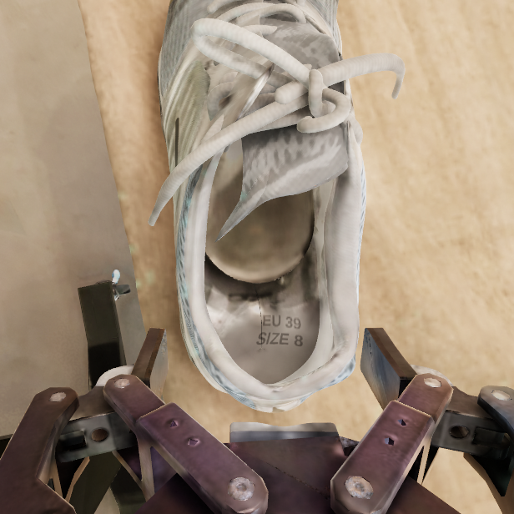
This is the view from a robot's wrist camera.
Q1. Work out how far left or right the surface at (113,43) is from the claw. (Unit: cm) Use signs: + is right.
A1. -8.6

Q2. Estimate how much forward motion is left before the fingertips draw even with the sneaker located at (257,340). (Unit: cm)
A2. 2.5

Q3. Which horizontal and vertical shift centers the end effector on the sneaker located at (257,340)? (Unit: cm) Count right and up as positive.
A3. [0.0, -2.0]

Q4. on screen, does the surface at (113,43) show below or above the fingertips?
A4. Above

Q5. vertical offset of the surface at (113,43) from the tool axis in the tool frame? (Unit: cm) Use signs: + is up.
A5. 13.5

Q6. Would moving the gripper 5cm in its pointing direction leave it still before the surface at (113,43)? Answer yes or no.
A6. Yes

